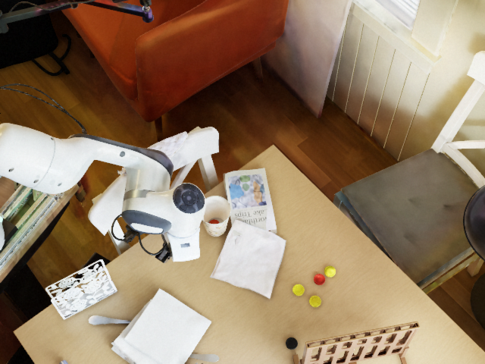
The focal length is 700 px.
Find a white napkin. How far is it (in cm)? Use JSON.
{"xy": [239, 263], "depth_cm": 191.4}
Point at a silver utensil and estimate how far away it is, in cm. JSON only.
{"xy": [100, 318], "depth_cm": 184.0}
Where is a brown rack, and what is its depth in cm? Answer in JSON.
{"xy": [392, 347], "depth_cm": 168.3}
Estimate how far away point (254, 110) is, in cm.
307.5
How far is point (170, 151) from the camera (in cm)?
188.7
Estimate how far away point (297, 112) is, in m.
3.067
